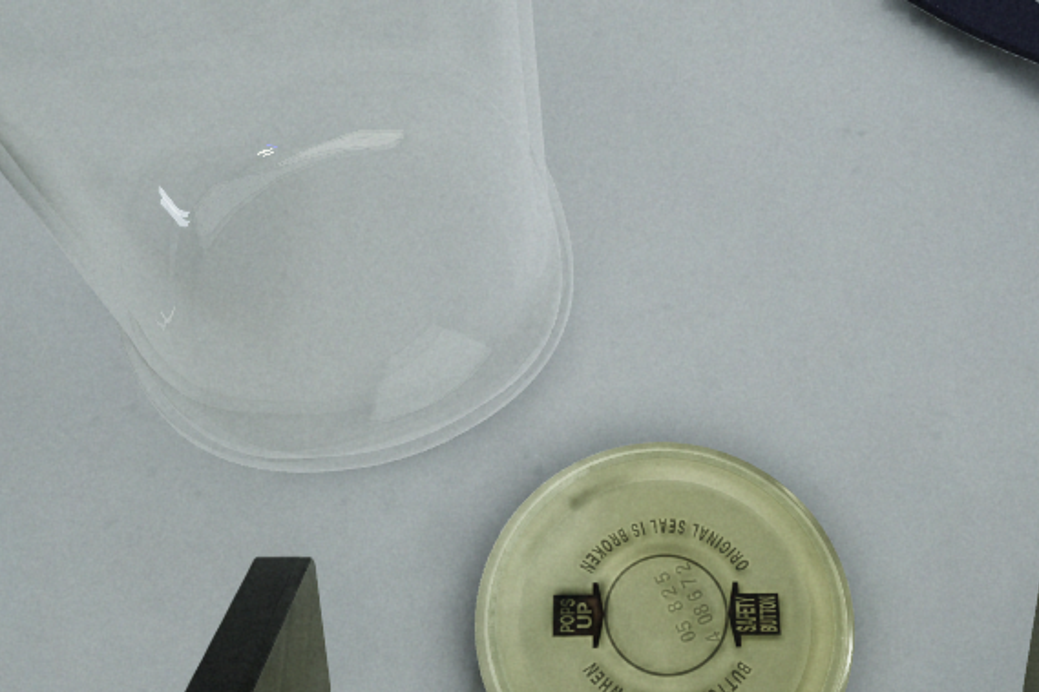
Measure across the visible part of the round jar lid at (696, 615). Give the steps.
Real span ~ 6.6 cm
Edge pixels: (474, 615), (854, 615)
Span in the image = 854 - 474 = 380 px
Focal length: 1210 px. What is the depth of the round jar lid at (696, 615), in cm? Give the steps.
Distance from the camera = focal length * real span / span in the image = 1210 * 6.6 / 380 = 21.0 cm
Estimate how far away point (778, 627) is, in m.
0.209
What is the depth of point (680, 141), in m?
0.265
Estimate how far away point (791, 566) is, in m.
0.214
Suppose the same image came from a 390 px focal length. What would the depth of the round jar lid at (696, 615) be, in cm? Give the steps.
Distance from the camera = focal length * real span / span in the image = 390 * 6.6 / 380 = 6.8 cm
